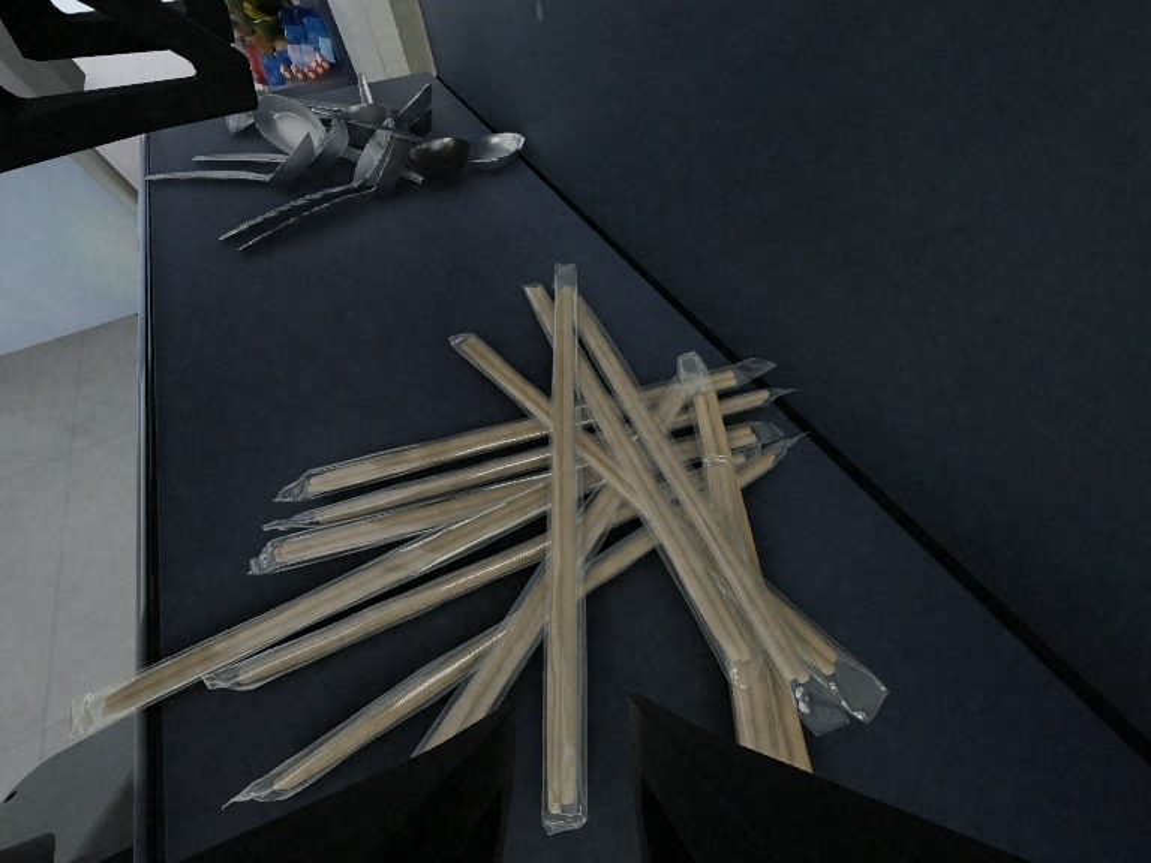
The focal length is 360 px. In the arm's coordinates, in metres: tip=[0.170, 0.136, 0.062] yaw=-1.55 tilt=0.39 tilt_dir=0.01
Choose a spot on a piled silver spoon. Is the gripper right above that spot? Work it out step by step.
Piled silver spoon: pixel (373, 150)
Going straight down, the gripper lands at: (572, 700)
Offset right in the picture ≈ -0.173 m
Offset up in the picture ≈ 0.386 m
Picture right, in the arm's axes = (cos(yaw), sin(yaw)) = (cos(-1.55), sin(-1.55)) = (0.021, -1.000)
Picture up, in the arm's axes = (-sin(yaw), cos(yaw)) = (1.000, 0.021)
Move = offset right * picture right + offset up * picture up = -0.173 * (0.021, -1.000) + 0.386 * (1.000, 0.021) = (0.382, 0.181) m
New position = tip + move = (0.170, 0.136) + (0.382, 0.181) = (0.552, 0.317) m
Length of the move = sqrt(0.382^2 + 0.181^2) = 0.423 m
Lined up (within 0.02 m)? 0.423 >= 0.02, so no
